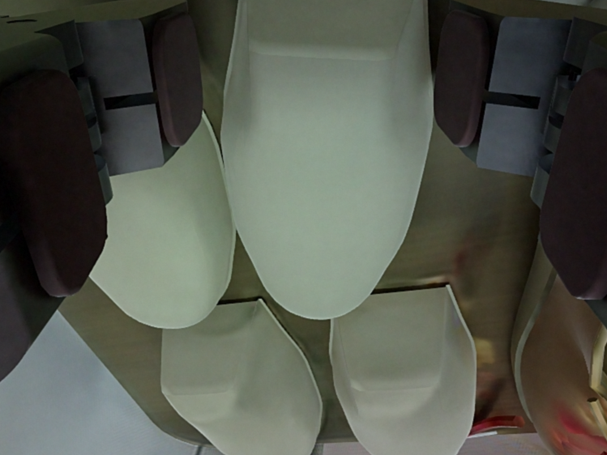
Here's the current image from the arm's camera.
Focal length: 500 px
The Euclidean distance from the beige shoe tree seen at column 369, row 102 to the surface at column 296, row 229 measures 55mm.
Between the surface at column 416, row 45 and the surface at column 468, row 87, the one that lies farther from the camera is the surface at column 416, row 45.
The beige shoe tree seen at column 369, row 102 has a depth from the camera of 131mm.
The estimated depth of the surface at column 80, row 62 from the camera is 92mm.
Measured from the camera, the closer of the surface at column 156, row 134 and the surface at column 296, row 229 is the surface at column 156, row 134.
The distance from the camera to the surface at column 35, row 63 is 66mm.
